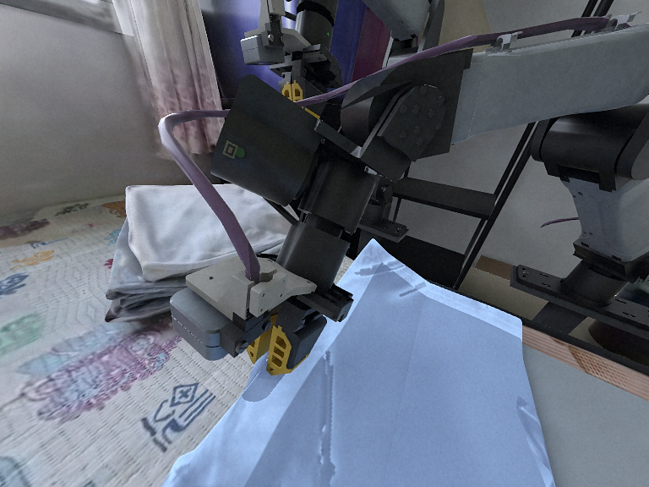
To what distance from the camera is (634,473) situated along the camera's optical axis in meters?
0.210

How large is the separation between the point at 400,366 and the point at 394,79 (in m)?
0.291

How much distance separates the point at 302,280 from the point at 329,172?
8.8 centimetres

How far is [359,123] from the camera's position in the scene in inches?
5.82

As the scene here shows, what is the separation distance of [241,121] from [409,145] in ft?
0.348

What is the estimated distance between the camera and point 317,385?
19.9 cm

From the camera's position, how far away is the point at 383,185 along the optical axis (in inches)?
21.22

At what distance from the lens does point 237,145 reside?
0.421ft

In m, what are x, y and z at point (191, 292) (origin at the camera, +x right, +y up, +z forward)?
(-0.079, -0.029, 0.122)

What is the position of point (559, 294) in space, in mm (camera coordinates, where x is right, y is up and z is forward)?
(455, -99, 403)

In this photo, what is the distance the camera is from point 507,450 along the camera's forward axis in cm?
20.7

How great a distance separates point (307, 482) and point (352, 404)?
0.068 metres

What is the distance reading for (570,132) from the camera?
0.725ft

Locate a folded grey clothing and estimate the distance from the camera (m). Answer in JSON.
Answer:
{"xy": [116, 309], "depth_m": 0.299}

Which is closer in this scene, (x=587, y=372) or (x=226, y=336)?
(x=226, y=336)

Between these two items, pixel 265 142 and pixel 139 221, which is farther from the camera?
pixel 139 221

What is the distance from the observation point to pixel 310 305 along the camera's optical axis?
15.9cm

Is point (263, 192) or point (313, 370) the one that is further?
point (313, 370)
